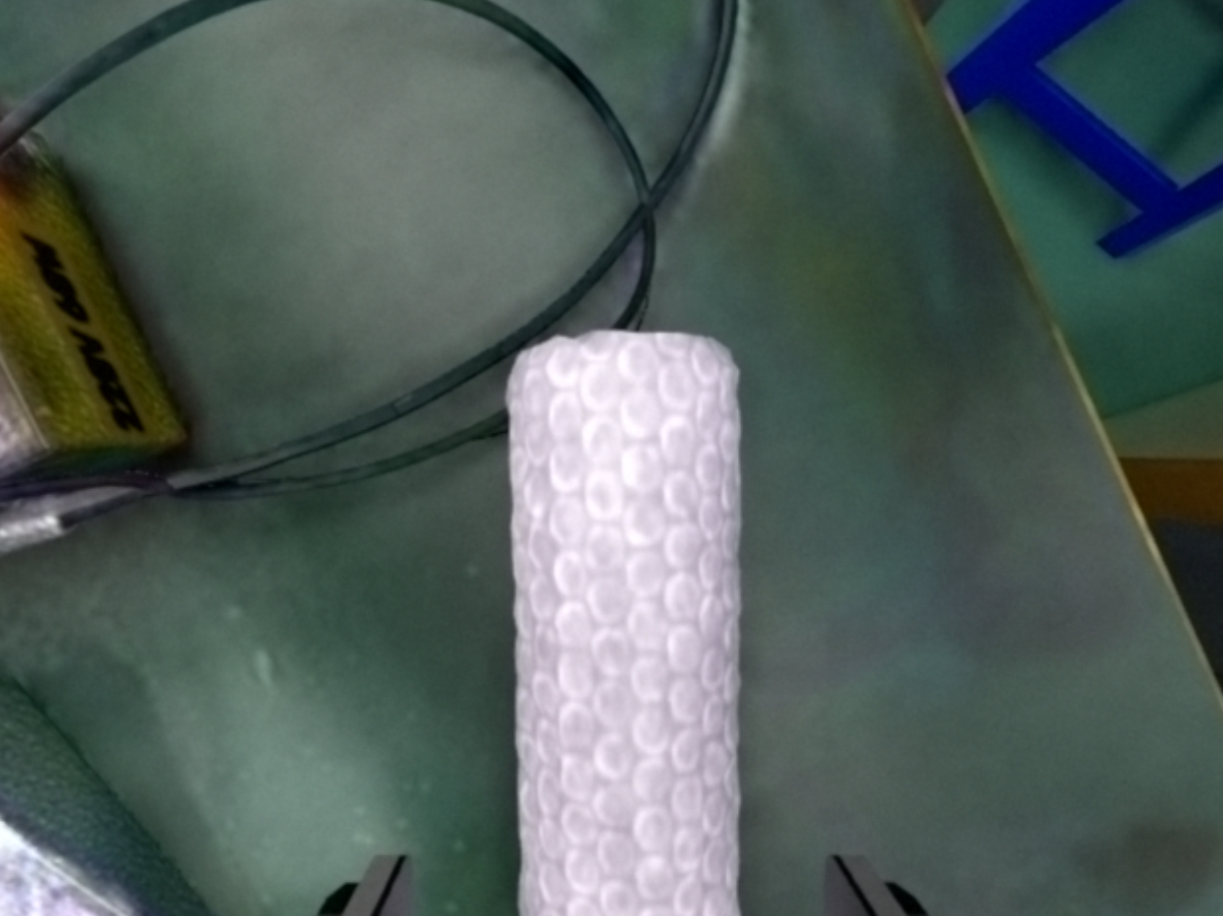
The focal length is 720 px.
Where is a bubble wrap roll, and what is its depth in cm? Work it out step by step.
Location: (611, 643)
Edge pixels: (516, 730), (738, 725)
Size in pixels = √((738 − 516)² + (730 − 725)²) = 222 px
Physical size ≈ 6.2 cm
Depth = focal length × physical size / size in pixels = 720 × 6.2 / 222 = 20.1 cm
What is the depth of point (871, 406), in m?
0.243
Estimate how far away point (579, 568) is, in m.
0.183
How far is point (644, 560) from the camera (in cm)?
18.0
